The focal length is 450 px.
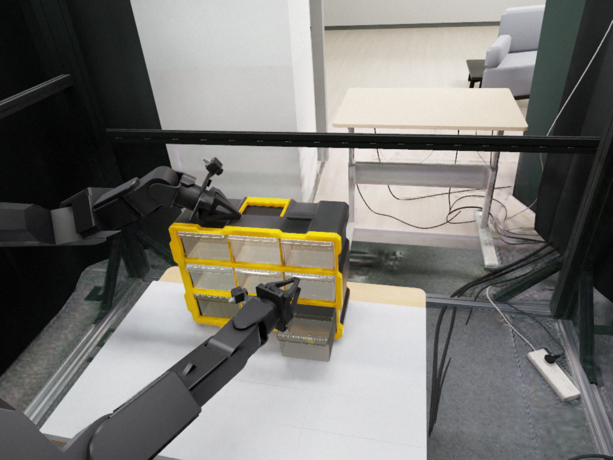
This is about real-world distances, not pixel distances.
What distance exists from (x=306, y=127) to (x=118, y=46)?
1166 mm

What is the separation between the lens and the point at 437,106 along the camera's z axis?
7.215 ft

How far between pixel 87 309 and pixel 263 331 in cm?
165.6

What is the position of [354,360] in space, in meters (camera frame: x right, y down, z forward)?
(0.114, 0.307, 1.065)

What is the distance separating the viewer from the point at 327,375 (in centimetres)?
103.2

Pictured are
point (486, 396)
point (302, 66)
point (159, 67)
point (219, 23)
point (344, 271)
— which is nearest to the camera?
point (344, 271)

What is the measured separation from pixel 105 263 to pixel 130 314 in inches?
56.81

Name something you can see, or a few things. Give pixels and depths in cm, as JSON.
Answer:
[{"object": "white power strip", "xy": [547, 369], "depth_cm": 173.2}]

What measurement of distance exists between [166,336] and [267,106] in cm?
155.0

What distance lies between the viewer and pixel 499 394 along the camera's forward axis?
168.5 centimetres

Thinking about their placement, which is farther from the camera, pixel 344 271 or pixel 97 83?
pixel 97 83

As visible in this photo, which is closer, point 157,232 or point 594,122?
point 594,122

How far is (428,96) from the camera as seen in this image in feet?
7.668

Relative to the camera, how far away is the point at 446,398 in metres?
1.686

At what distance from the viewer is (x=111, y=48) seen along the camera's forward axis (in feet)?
6.032

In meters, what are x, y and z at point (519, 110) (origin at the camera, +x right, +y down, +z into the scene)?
(0.984, -0.552, 2.089)

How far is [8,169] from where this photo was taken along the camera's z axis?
184.6 centimetres

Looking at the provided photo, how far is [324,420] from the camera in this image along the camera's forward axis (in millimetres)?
939
